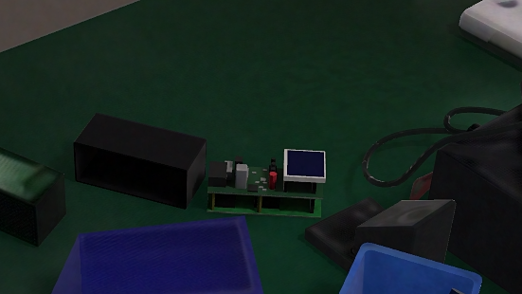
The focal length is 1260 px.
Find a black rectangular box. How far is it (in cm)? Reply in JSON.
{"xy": [99, 163], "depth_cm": 103.5}
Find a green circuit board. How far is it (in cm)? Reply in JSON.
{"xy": [297, 192], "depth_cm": 98.1}
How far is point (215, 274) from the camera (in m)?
0.852
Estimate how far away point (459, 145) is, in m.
0.930
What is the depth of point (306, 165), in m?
0.975
